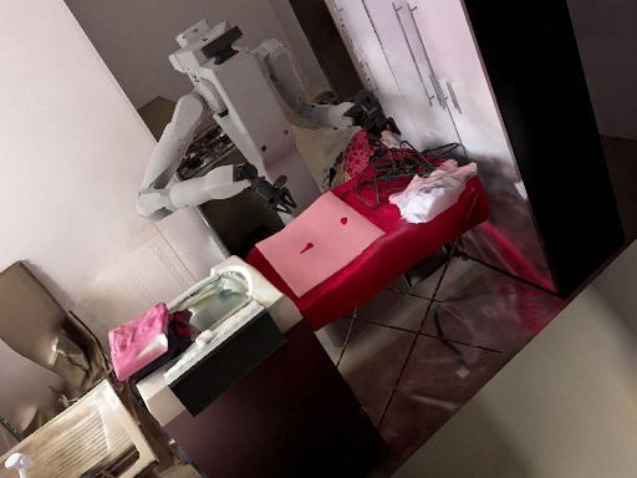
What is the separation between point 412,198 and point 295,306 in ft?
1.92

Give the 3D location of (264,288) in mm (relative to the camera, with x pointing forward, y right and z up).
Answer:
(2258, -187, -170)

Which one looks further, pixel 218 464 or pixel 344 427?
pixel 344 427

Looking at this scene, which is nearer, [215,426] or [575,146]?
[215,426]

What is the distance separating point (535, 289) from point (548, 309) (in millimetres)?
150

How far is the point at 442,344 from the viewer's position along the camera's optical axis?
9.884 feet

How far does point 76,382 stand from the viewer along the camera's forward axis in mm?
3102

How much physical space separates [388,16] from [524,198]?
2.930 feet

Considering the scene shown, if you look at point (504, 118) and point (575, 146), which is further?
point (575, 146)

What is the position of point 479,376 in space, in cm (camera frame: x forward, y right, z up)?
(277.2, 68.4, -58.4)

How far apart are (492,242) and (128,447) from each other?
1.80 m

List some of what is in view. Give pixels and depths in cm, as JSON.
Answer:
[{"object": "crumpled garment", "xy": [418, 199], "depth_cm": 235.8}, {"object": "folded pink garment", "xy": [132, 351], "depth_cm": 211.1}, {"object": "pink towel", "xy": [329, 227], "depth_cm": 258.5}]

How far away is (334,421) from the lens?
245.1cm

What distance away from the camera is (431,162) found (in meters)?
2.67

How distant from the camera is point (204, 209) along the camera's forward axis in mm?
3684

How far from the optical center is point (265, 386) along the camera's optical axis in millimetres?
2262

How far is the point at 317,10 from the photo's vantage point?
3.93m

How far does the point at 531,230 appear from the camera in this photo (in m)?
2.71
